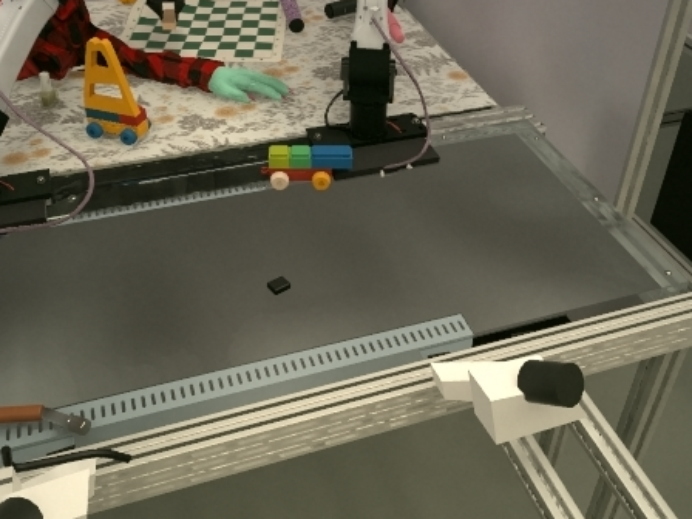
Prompt: If I'm looking through this camera, how far away is the toy cart @ column 323, row 156? Use a full sentence.
Response: The scene depth at the toy cart @ column 323, row 156 is 1.19 m.

Prompt: Need to know how much deeper the colourful toy block vehicle @ column 110, row 116 is than the spot at column 660, row 93. Use a full sentence.
Response: From the viewpoint, the colourful toy block vehicle @ column 110, row 116 is farther than the spot at column 660, row 93 by approximately 0.19 m.

Prompt: So how far is the toy cart @ column 323, row 156 from the colourful toy block vehicle @ column 110, row 116? Reply in plain English.
Response: Straight-line distance, the toy cart @ column 323, row 156 to the colourful toy block vehicle @ column 110, row 116: 0.39 m.

Prompt: What is the depth value of the purple glitter microphone @ column 292, row 16? Use a full sentence.
Response: The distance from the camera to the purple glitter microphone @ column 292, row 16 is 1.68 m.

Prompt: Which object has the greater depth, the spot at column 380, row 125 or the spot at column 277, row 292? Use a full sentence.
Response: Comparing the spot at column 380, row 125 with the spot at column 277, row 292, the object at greater depth is the spot at column 380, row 125.

Prompt: So which is further, the spot at column 105, row 122 or the spot at column 10, row 14? Use a full sentence.
Response: Comparing how far the spot at column 105, row 122 and the spot at column 10, row 14 are from the camera, the farther is the spot at column 105, row 122.

